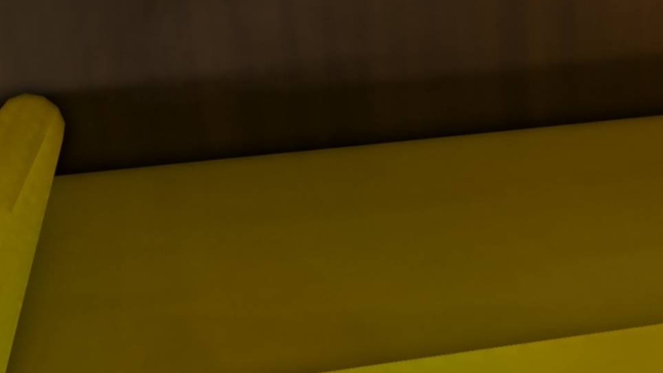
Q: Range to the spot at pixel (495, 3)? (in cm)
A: It's roughly 11.6 cm from the lens.
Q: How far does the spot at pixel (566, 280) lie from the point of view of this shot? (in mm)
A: Close to 71 mm.
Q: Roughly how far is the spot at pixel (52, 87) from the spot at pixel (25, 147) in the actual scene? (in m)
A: It's about 0.023 m.
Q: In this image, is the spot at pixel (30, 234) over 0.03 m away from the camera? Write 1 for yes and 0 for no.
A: 1
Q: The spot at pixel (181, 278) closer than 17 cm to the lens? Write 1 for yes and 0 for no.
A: 1
